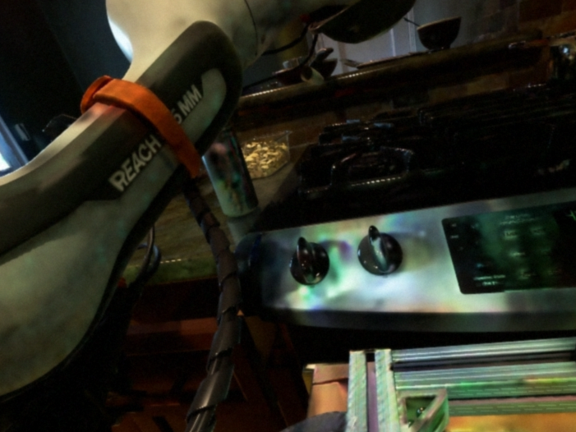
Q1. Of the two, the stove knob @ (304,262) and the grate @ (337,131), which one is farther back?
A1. the grate

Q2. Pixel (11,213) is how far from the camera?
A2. ~5.5 inches

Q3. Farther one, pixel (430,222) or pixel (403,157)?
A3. pixel (403,157)

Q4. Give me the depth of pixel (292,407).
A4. ~20.3 inches

